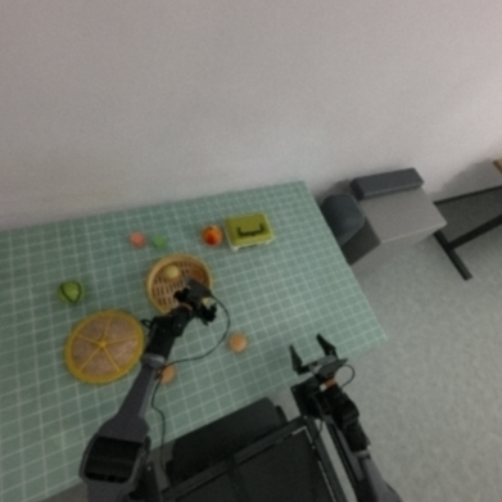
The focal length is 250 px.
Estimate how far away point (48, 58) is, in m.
0.529
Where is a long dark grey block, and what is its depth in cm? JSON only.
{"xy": [399, 184], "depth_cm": 140.6}
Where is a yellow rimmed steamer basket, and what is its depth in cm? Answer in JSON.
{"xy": [152, 283], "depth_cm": 89.8}
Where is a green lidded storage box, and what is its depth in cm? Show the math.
Position in the image: (252, 236)
Opposite edges: (226, 235), (269, 227)
Span in the image = sqrt((269 - 226)^2 + (235 - 227)^2) = 44 px
Real span ≈ 18.0 cm
Distance from the camera = focal length * real span / span in the image = 250 * 18.0 / 44 = 102.3 cm
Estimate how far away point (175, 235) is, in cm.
100.9
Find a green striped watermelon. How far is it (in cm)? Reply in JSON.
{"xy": [64, 292], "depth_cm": 77.7}
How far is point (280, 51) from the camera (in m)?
0.684
